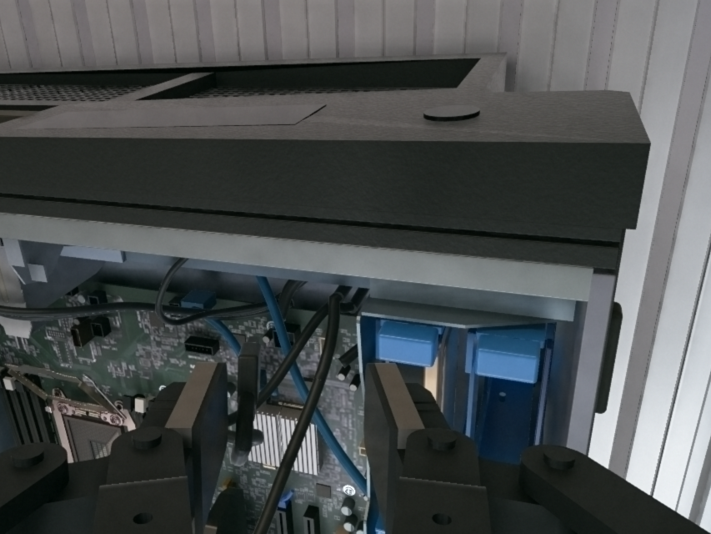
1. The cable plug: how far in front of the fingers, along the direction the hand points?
1.2 cm
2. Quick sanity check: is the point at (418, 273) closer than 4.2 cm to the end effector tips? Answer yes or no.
No
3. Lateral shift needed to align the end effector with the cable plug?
1.2 cm left
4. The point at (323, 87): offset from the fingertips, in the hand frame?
1.3 cm right; 8.3 cm up; 19.3 cm forward
